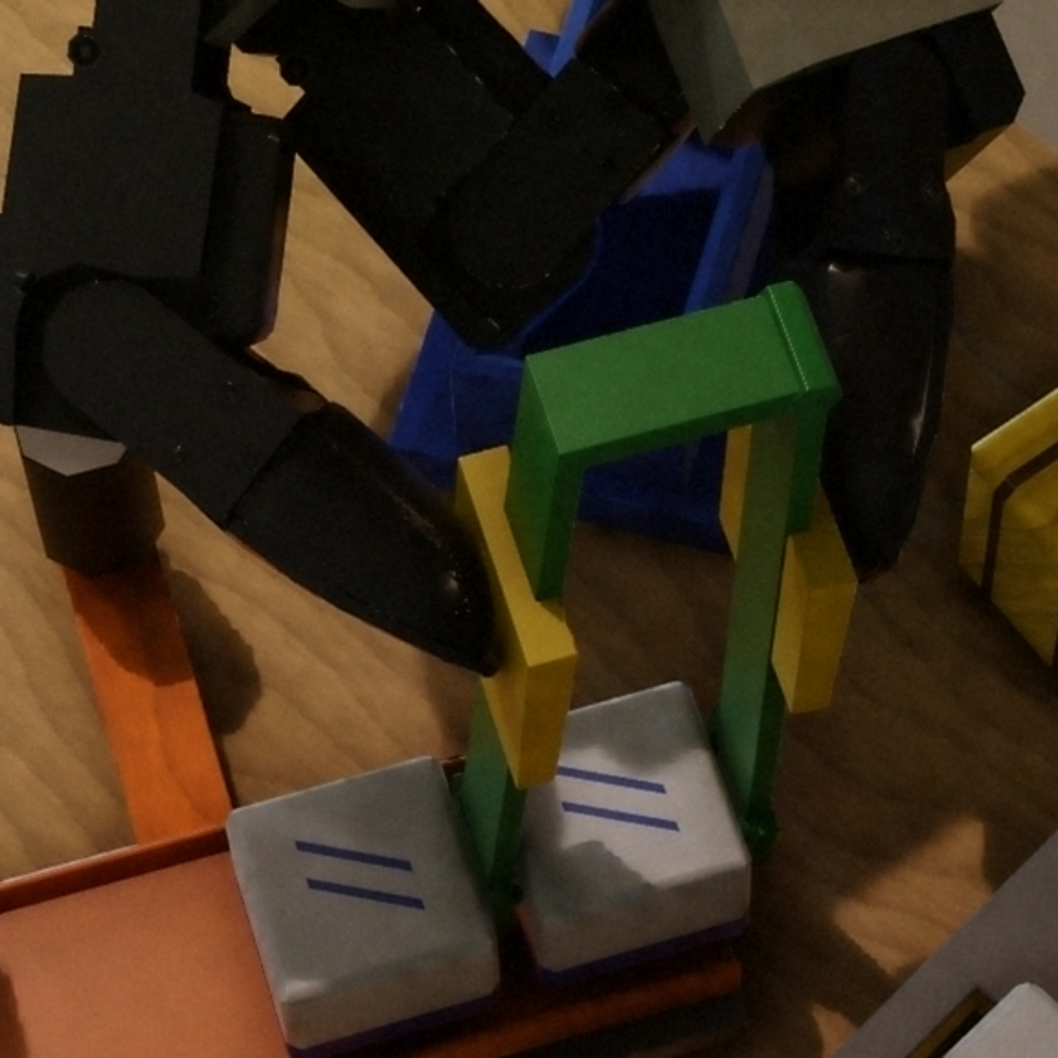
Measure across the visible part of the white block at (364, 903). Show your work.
True size: about 3.1 cm
Edges: (329, 782), (402, 1033)
Size in the image = sqrt((402 - 329)^2 + (1033 - 782)^2) = 261 px
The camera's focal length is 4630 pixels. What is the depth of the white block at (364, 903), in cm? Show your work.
Distance = focal length * true size / size in the image = 4630 * 3.1 / 261 = 55.0 cm
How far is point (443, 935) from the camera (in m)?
0.53
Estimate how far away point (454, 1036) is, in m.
0.55
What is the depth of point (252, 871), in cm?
53.3
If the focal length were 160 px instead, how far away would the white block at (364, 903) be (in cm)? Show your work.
Distance = focal length * true size / size in the image = 160 * 3.1 / 261 = 1.9 cm
